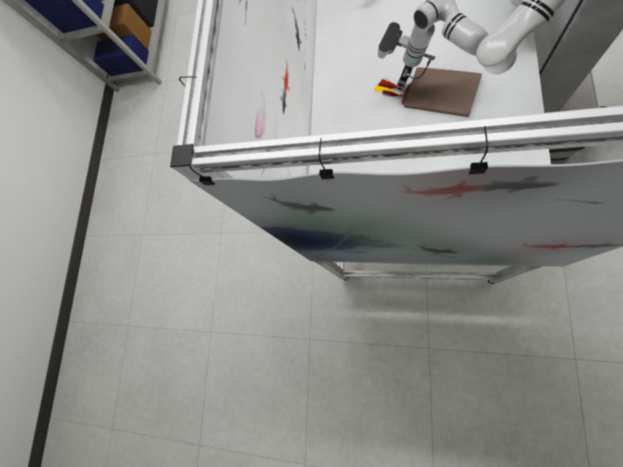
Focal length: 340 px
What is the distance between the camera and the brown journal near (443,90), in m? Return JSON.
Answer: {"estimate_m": 1.189}
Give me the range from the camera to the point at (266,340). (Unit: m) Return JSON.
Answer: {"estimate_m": 1.911}
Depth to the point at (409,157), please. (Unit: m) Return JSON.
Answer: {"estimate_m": 0.436}
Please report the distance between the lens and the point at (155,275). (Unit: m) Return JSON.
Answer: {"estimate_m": 2.181}
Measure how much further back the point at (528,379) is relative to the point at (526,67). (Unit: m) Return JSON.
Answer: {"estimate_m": 0.433}
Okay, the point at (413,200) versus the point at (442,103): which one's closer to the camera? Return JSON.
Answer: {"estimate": "point at (413,200)"}
